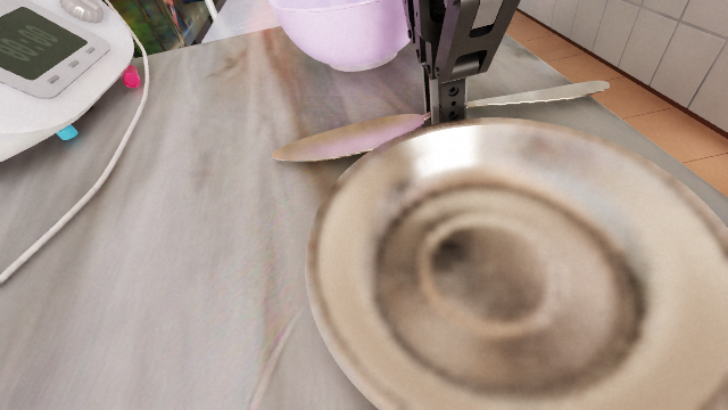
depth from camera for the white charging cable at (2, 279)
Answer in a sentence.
The white charging cable at (2, 279) sits about 19.3 cm away.
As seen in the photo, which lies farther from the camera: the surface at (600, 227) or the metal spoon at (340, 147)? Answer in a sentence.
The metal spoon at (340, 147) lies farther out.
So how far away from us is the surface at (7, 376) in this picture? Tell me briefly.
Close to 15.3 cm.
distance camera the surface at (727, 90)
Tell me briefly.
Looks like 116.8 cm.
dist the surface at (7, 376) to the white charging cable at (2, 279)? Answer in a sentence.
That's roughly 7.1 cm.
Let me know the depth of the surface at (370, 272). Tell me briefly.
About 15.7 cm.
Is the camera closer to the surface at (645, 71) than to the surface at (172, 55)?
no
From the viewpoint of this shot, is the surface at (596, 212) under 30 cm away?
yes
